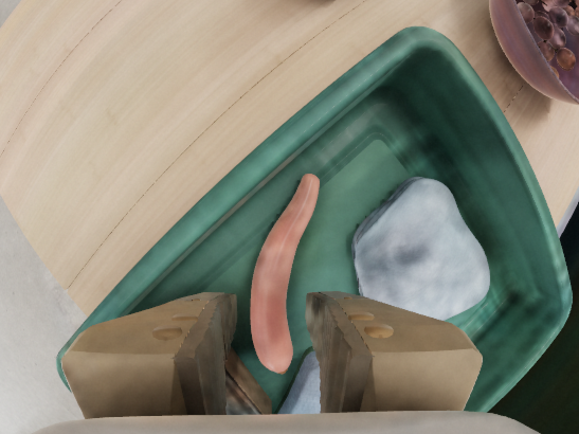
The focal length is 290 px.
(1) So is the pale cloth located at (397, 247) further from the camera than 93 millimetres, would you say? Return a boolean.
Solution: True
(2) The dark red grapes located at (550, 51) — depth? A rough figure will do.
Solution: 15 centimetres.
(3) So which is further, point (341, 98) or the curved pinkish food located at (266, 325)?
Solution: The curved pinkish food located at (266, 325).
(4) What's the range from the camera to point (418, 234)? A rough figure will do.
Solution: 19 centimetres.
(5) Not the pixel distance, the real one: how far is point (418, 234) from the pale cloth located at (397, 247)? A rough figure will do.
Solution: 2 centimetres.
